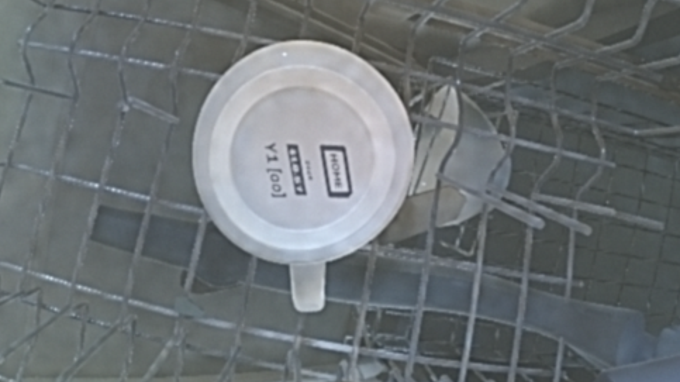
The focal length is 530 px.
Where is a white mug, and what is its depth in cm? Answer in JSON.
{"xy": [262, 174], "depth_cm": 19.7}
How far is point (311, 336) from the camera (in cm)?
60.7
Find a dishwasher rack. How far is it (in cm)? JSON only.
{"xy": [627, 340], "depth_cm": 23.5}
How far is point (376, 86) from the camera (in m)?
0.192
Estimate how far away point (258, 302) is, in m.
0.551
